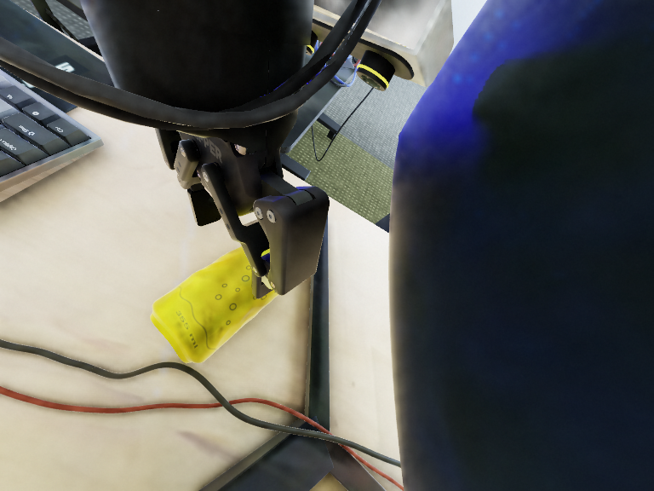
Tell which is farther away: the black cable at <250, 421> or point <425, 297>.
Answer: black cable at <250, 421>
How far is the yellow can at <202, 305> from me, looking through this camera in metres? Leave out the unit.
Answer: 0.175
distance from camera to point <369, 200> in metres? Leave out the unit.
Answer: 1.400
